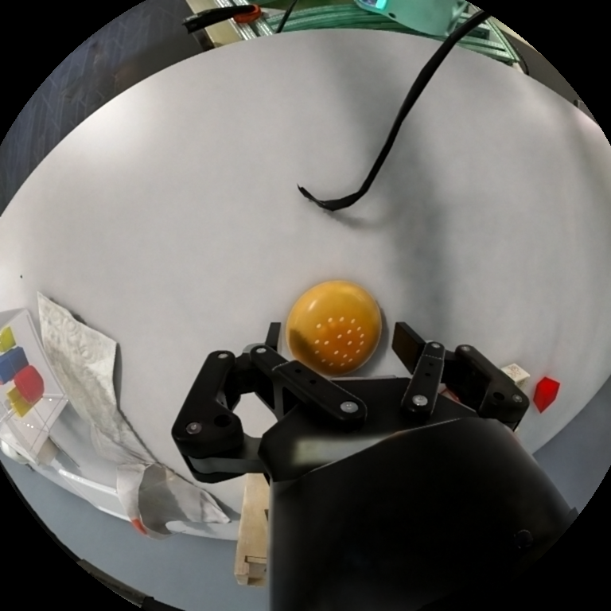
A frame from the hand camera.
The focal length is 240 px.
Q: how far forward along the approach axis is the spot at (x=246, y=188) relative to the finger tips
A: 0.007 meters
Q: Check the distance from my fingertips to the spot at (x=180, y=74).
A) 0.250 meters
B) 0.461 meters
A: A
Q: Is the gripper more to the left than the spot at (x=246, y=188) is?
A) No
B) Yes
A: A
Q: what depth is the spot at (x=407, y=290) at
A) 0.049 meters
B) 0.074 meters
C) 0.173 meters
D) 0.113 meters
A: C
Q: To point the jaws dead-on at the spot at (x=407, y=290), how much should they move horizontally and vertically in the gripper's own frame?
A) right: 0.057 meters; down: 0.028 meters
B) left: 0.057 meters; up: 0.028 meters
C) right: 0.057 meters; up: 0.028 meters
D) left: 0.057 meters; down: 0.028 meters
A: C
